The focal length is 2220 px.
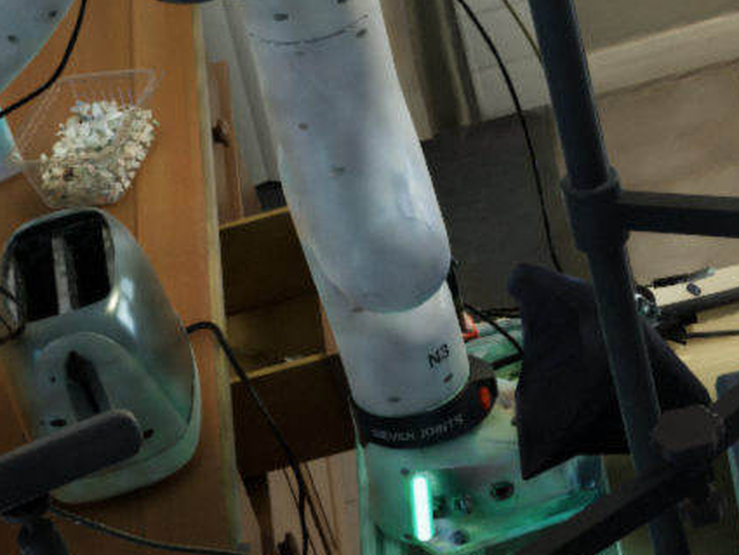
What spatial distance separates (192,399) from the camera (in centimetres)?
209.4

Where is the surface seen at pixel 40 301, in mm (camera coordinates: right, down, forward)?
(-323, 24, 2175)

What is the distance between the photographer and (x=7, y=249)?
211.7 centimetres

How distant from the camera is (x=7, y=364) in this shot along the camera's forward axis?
6.637 feet

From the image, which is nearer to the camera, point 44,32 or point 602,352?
point 44,32

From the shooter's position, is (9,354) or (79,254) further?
(79,254)

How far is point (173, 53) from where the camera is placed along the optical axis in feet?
9.04

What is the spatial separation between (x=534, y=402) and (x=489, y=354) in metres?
0.31

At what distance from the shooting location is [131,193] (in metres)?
2.51

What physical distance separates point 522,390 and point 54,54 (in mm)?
1074

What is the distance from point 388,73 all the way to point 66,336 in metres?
0.40

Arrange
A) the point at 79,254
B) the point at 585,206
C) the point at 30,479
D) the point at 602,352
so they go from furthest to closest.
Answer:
the point at 79,254
the point at 602,352
the point at 585,206
the point at 30,479

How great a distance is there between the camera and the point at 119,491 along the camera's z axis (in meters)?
2.05

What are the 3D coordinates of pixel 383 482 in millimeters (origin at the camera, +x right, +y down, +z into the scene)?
(13, 189, 2044)

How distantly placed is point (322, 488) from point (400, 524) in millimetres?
1027

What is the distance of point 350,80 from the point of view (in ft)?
5.87

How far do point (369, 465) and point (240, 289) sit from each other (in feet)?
2.13

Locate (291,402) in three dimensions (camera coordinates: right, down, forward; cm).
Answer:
(-8.4, 13.5, 238.5)

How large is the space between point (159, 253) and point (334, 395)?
0.24 metres

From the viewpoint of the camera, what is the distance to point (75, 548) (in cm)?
202.2

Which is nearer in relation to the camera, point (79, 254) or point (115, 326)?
point (115, 326)

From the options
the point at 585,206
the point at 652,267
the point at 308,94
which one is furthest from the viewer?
the point at 652,267

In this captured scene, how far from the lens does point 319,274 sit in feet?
6.46
